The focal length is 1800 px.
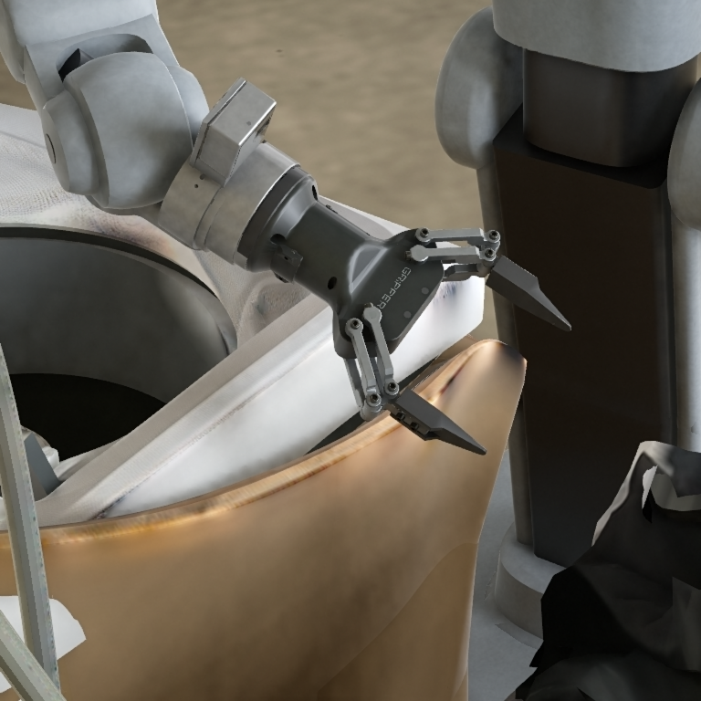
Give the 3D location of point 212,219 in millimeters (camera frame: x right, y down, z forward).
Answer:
(-82, -78, 1066)

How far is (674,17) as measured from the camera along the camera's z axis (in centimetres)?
135.5

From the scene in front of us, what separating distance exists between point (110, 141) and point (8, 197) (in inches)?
18.20

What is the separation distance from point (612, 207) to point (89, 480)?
58.9 cm

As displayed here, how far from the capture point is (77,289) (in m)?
1.522

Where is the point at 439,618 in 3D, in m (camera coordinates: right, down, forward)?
(0.073, 0.218, 1.465)

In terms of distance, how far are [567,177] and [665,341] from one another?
0.187 m

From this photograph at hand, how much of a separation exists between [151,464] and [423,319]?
0.923 feet

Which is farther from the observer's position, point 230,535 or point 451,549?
point 451,549

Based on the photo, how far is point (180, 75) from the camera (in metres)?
1.094

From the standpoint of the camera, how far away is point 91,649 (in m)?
1.045

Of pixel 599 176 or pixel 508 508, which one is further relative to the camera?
pixel 508 508

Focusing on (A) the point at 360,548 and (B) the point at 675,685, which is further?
(A) the point at 360,548

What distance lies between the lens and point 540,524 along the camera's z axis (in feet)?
6.048

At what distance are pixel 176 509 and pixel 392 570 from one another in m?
0.304

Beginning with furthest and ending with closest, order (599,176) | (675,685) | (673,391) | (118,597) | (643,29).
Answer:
(673,391), (599,176), (643,29), (118,597), (675,685)

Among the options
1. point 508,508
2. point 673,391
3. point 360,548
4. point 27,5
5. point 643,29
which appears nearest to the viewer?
point 27,5

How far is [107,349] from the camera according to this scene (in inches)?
60.77

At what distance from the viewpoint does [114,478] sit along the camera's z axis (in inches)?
41.87

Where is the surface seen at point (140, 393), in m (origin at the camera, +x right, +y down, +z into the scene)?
(-0.189, 0.039, 1.616)

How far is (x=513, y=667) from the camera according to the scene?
1861mm

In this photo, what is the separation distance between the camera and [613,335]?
1.593m

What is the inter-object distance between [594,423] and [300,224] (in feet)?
2.274
